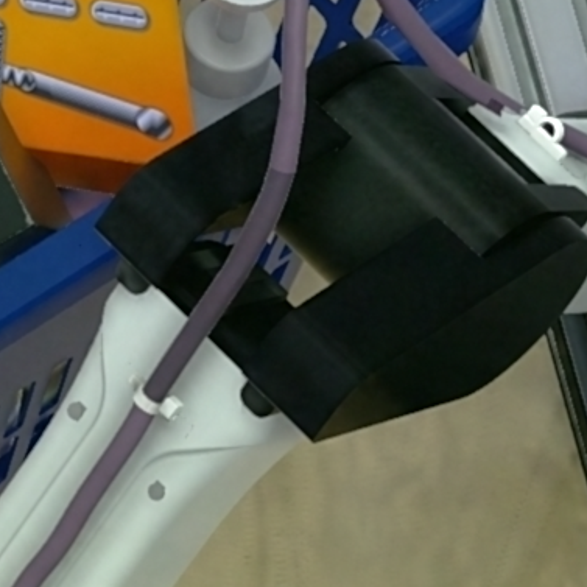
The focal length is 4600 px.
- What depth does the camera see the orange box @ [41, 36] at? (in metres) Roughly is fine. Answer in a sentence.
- The photo places the orange box @ [41, 36] at a depth of 1.5m.
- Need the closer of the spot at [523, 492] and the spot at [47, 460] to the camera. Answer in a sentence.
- Depth-wise, of the spot at [523, 492] and the spot at [47, 460], the nearer is the spot at [47, 460].
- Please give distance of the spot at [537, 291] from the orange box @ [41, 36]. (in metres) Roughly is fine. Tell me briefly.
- The spot at [537, 291] and the orange box @ [41, 36] are 0.3m apart.
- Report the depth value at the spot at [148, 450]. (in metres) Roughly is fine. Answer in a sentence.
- The photo places the spot at [148, 450] at a depth of 1.3m.
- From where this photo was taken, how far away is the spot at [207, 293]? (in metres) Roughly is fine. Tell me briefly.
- The camera depth at the spot at [207, 293] is 1.3m.
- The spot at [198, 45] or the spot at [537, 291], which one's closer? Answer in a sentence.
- Out of the spot at [537, 291] and the spot at [198, 45], closest to the camera is the spot at [537, 291].
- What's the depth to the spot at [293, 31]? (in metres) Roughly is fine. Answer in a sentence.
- The spot at [293, 31] has a depth from the camera of 1.2m.
